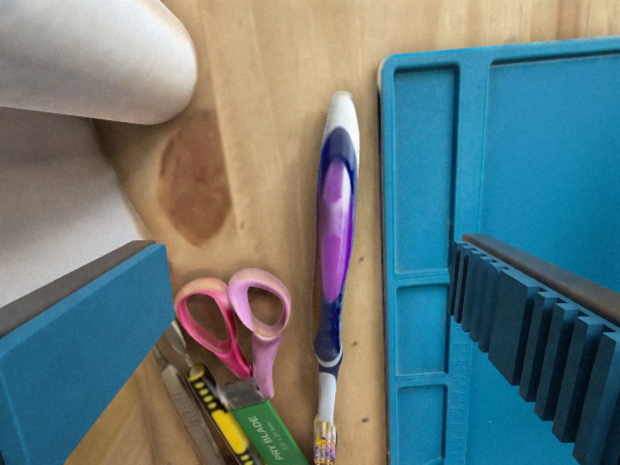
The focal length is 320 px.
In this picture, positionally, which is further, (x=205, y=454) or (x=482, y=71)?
(x=205, y=454)

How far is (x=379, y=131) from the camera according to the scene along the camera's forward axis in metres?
0.133

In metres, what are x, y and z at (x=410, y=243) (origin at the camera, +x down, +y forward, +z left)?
(0.005, 0.148, -0.047)

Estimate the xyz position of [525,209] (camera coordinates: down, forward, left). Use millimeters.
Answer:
(-10, 145, -98)

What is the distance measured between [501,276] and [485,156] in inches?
3.74

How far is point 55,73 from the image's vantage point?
0.214 ft

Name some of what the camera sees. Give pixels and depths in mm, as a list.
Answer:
- purple toothbrush (329,270): 139 mm
- pink scissors (269,342): 154 mm
- scalpel handle (192,427): 173 mm

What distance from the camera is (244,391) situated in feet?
0.528

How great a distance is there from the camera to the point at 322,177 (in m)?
0.130

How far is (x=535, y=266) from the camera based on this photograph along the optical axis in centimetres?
6.0

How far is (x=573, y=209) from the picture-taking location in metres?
0.145

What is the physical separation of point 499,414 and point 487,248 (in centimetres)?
15.4

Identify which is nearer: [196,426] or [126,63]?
[126,63]

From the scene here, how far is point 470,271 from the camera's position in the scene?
74 mm

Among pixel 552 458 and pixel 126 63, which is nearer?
pixel 126 63

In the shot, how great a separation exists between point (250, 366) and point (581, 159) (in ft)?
0.594

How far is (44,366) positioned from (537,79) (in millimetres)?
175

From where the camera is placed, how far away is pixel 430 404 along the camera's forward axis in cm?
17.2
